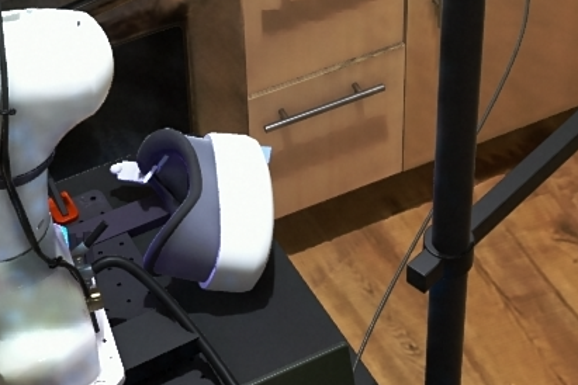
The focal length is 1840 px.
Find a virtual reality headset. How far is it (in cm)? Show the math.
Position in the image: (220, 249)
Opposite edges: (184, 279), (197, 137)
Span in the image = √((197 − 184)² + (279 − 137)²) = 143 px
True span ≈ 15.4 cm
Depth = focal length × true span / span in the image = 1840 × 15.4 / 143 = 198.2 cm
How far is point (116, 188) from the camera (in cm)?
208.9
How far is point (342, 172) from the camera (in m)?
2.923
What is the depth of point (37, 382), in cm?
176.0
